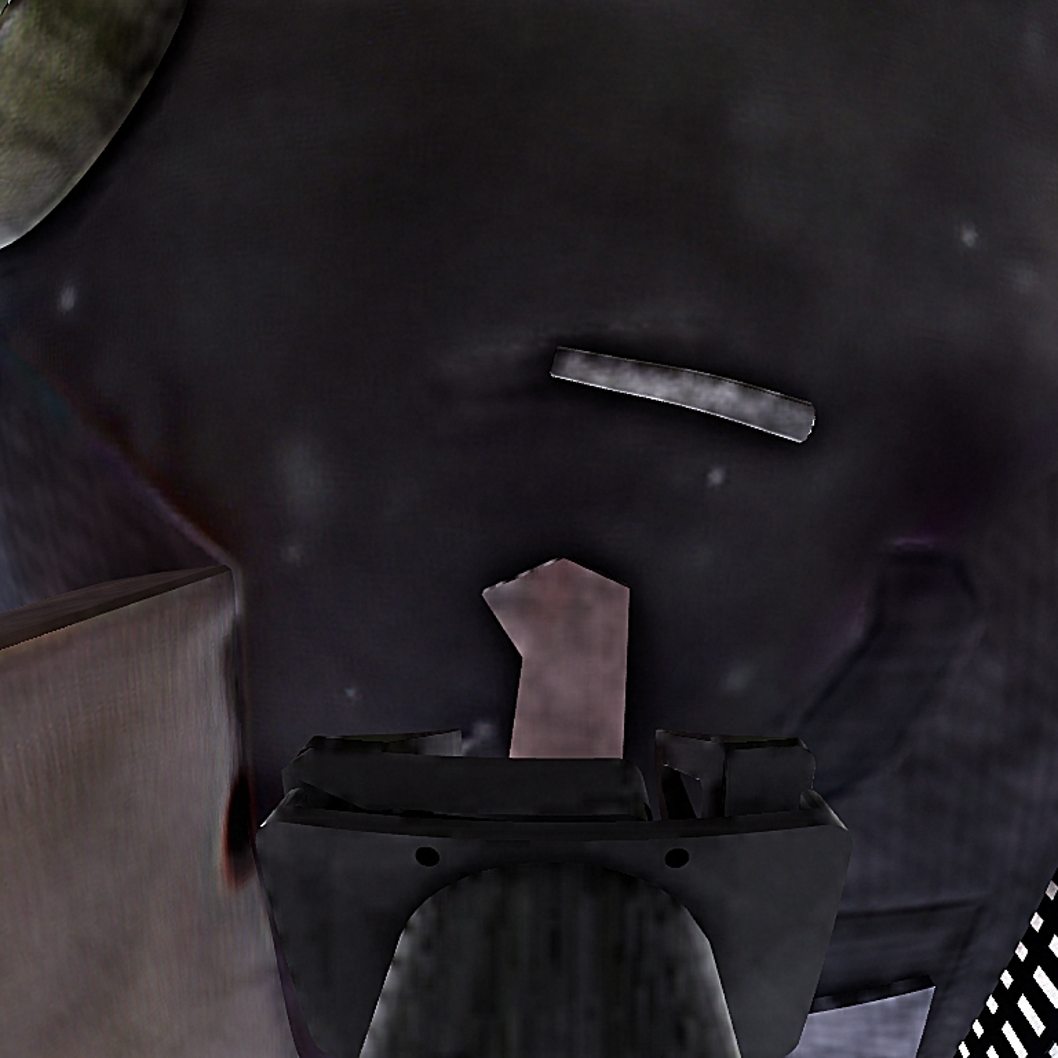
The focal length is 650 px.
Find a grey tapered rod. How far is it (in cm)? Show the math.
Position in the image: (608, 371)
Endpoints: (553, 354), (814, 423)
Size in the image = sqrt((814 - 553)^2 + (423 - 354)^2) = 270 px
True size: about 7.4 cm
Depth = focal length * true size / size in the image = 650 * 7.4 / 270 = 17.8 cm
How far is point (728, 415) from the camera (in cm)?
17.0
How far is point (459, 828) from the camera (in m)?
0.096
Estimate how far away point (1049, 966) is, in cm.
19.1
